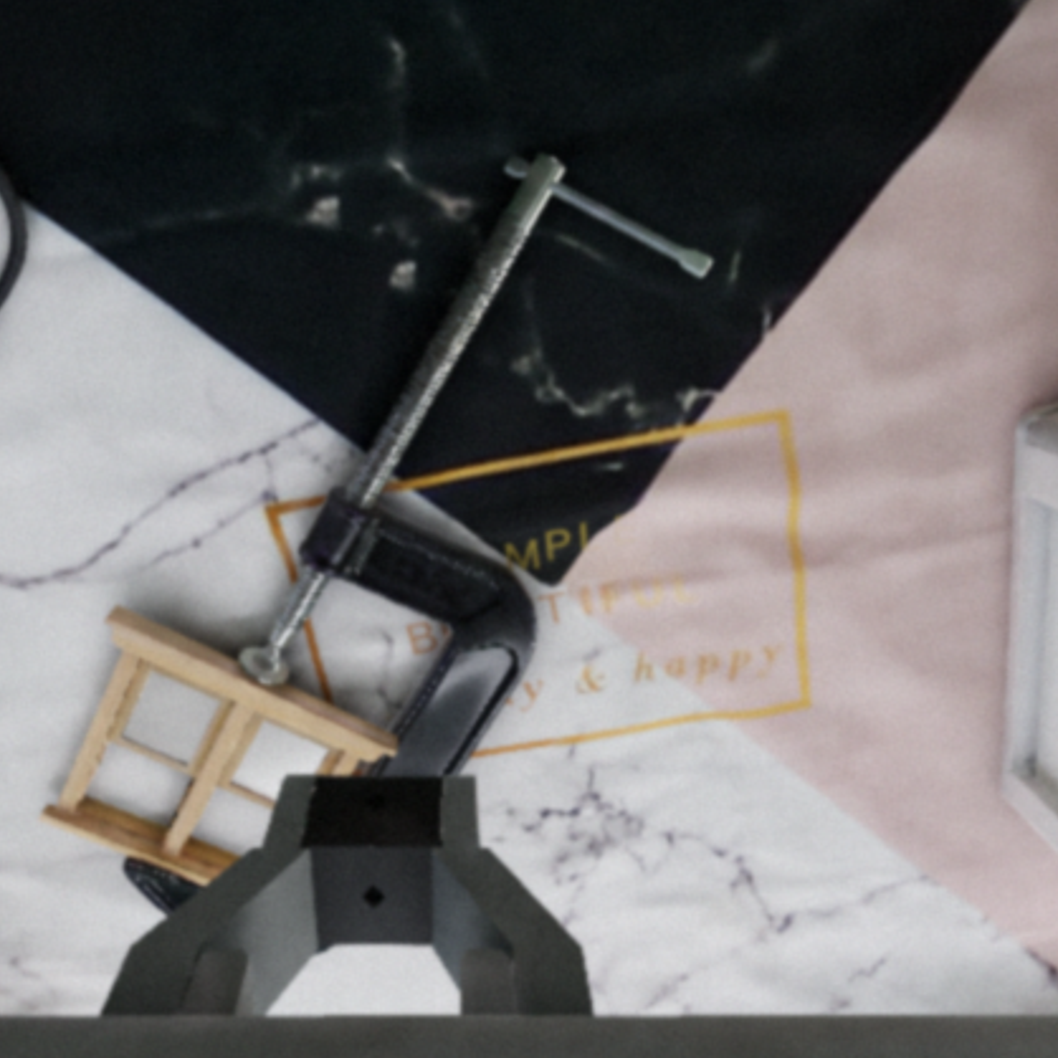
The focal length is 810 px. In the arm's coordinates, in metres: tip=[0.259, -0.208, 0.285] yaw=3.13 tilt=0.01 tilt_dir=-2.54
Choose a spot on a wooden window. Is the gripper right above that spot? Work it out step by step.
Wooden window: at (201, 715)
Spot straight below the gripper: (424, 414)
Offset right in the picture ≈ -0.122 m
Offset up in the picture ≈ -0.162 m
Picture right, in the arm's axes = (cos(yaw), sin(yaw)) = (cos(3.13), sin(3.13)) = (-1.000, 0.012)
Picture up, in the arm's axes = (-sin(yaw), cos(yaw)) = (-0.012, -1.000)
Move = offset right × picture right + offset up × picture up = -0.122 × (-1.000, 0.012) + (-0.162) × (-0.012, -1.000) = (0.124, 0.161) m
Target = tip + move = (0.259, -0.208) + (0.124, 0.161) = (0.383, -0.047) m
Length of the move = √(0.124² + 0.161²) = 0.203 m
Lined up (within 0.02 m)? 0.203 ≥ 0.02, so no
